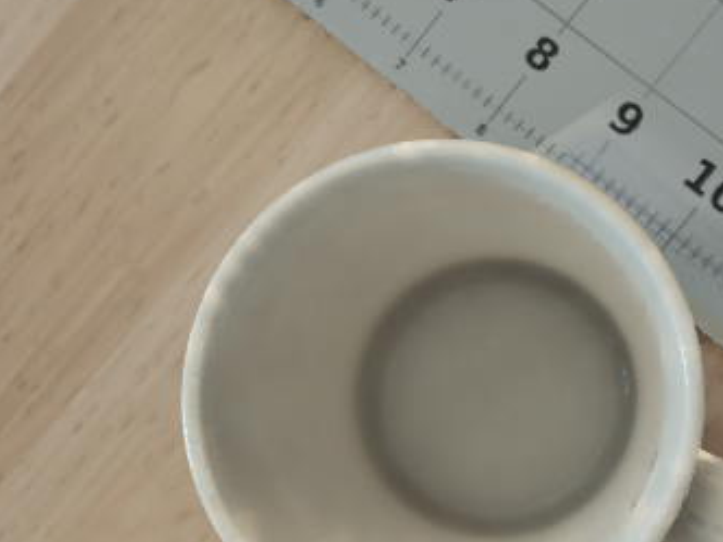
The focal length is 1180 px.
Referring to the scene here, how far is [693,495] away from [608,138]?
0.11 metres

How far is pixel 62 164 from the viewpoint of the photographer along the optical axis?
0.30m

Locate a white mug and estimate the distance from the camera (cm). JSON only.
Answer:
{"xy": [430, 473], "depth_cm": 26.9}

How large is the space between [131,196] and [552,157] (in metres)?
0.10

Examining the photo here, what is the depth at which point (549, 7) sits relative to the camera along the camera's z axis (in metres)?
0.28

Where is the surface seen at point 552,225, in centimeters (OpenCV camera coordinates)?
(3.4, -0.8, 20.6)

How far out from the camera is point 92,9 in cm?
30.8

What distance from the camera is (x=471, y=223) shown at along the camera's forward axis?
0.741ft

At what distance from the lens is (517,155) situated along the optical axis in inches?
7.03

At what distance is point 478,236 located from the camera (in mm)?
239

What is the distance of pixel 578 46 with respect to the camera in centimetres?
27.6

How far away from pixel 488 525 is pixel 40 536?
0.11m

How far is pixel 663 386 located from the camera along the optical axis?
190 millimetres

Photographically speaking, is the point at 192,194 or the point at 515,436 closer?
the point at 515,436

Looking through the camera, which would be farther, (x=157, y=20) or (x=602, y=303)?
(x=157, y=20)

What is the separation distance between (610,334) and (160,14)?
0.14 m

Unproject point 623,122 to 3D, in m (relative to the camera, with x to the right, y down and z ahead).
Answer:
(0.061, -0.034, 0.271)

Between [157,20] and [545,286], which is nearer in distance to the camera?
[545,286]
